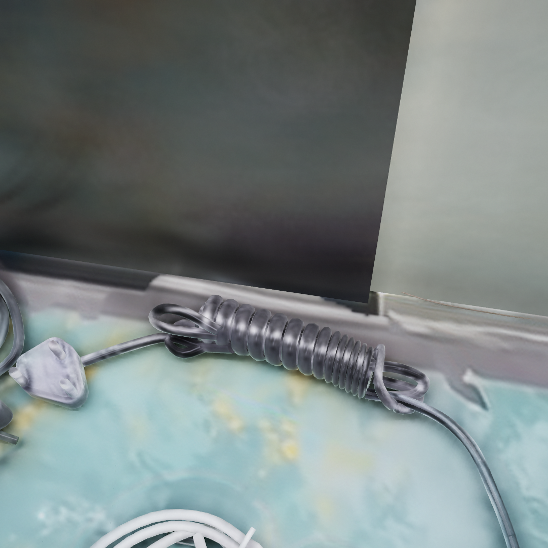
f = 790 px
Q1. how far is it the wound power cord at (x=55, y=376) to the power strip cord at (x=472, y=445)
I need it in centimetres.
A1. 20.5

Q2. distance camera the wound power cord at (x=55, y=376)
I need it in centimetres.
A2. 39.0

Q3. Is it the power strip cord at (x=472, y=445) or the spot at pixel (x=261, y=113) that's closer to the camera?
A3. spot at pixel (x=261, y=113)

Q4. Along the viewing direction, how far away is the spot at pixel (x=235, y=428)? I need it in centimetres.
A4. 39.0

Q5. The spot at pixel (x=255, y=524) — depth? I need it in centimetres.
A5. 36.8

